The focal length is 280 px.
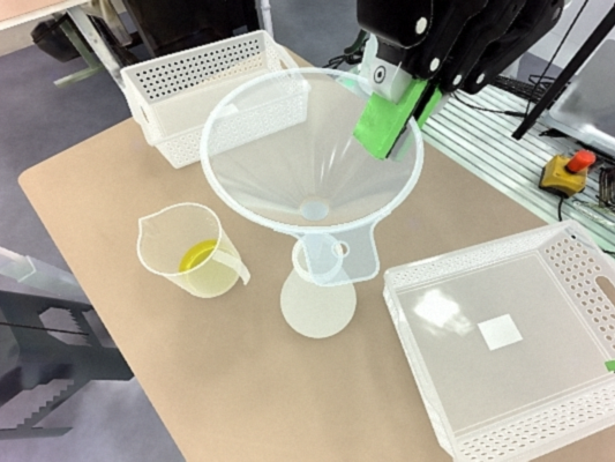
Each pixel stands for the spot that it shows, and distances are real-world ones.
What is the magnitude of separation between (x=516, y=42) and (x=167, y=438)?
1423 mm

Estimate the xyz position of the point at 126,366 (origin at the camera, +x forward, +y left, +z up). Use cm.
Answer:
(112.8, 68.1, -51.9)

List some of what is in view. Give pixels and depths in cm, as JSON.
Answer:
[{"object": "clear plastic funnel", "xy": [255, 153], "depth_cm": 15.4}, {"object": "clear beaker", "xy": [190, 265], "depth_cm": 41.4}, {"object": "white plastic basket", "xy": [175, 111], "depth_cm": 59.0}, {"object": "stop switch", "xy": [570, 174], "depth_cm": 58.3}]

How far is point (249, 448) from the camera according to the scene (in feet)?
1.07

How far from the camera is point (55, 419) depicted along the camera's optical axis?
113.2 cm

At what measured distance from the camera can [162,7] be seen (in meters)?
1.21

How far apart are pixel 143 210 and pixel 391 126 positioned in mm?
470

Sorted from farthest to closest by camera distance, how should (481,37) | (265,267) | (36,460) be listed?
1. (36,460)
2. (265,267)
3. (481,37)

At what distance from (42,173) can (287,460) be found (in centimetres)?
60.5

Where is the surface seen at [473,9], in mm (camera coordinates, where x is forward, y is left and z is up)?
(98, -61, 81)

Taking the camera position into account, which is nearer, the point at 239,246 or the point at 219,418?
the point at 219,418

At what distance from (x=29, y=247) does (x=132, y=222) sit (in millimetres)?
1460

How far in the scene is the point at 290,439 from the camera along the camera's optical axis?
32.8cm

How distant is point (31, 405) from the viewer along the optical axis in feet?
3.80

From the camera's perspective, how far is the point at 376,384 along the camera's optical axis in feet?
1.14

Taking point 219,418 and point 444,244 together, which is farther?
point 444,244

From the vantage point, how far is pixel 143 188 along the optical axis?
0.51m

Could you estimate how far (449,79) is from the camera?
0.394 feet
